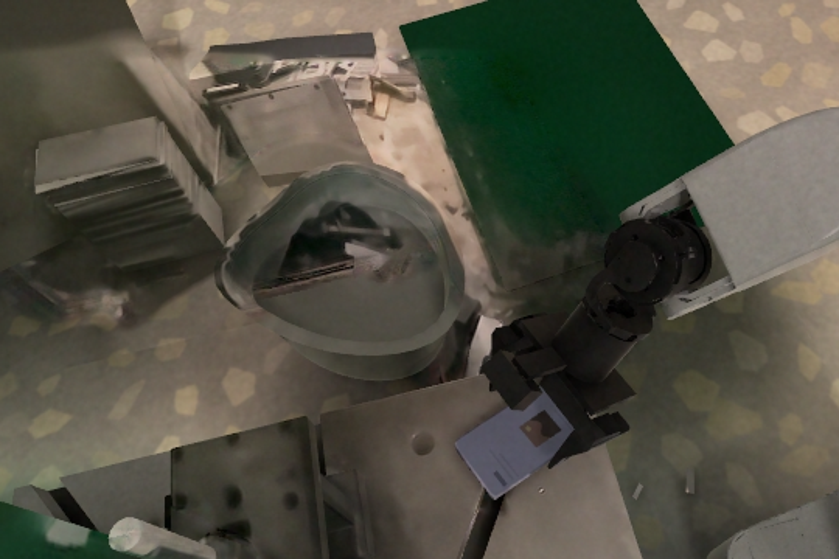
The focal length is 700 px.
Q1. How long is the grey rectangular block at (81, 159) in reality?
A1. 0.25 m

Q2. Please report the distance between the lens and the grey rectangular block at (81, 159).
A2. 1.46 m

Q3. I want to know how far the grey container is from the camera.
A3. 1.40 m

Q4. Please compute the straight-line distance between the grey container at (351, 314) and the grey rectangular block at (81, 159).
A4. 0.67 m

